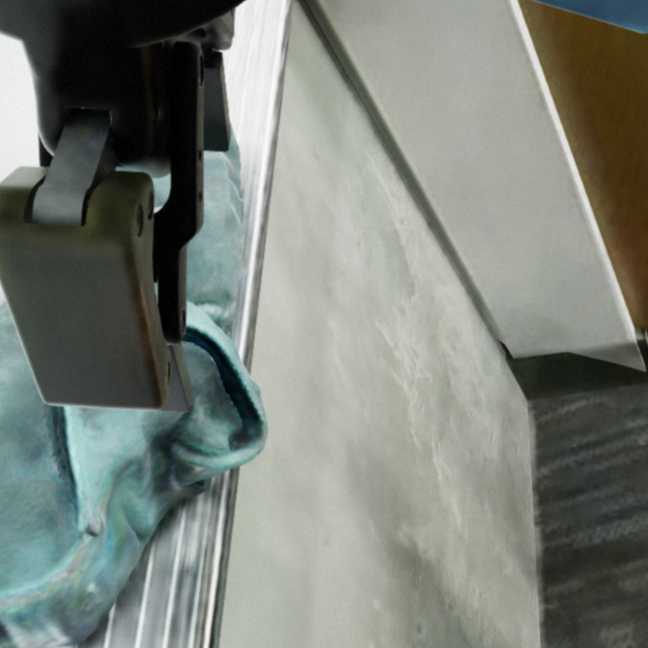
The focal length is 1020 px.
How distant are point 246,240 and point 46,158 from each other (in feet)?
0.739

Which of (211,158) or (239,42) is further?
(239,42)

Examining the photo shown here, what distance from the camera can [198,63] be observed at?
0.221 m

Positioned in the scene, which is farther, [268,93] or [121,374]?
[268,93]

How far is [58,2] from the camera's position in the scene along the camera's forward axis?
17.9cm

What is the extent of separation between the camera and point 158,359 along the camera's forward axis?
8.42 inches

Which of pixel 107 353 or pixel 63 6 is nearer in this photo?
pixel 63 6

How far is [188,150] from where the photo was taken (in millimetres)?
223

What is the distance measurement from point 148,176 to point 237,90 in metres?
0.336

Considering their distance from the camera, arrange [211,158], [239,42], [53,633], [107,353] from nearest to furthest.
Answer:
1. [107,353]
2. [53,633]
3. [211,158]
4. [239,42]

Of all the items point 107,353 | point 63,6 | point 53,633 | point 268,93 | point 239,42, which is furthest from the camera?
point 239,42

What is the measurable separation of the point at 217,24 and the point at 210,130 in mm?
76

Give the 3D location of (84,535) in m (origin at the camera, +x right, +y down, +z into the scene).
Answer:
(-0.077, 0.067, 0.323)

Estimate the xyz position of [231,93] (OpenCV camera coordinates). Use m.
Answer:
(-0.047, -0.118, 0.522)

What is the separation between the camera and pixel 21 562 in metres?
0.326

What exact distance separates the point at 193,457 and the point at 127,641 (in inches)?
3.07

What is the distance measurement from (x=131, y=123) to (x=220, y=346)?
0.153 metres

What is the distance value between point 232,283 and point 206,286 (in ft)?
0.042

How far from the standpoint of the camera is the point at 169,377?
0.749ft

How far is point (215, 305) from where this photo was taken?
40.7 centimetres

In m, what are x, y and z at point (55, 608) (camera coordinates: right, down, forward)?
(-0.091, 0.096, 0.341)

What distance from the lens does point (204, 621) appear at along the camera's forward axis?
355 millimetres

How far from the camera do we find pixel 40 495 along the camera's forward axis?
32.7cm
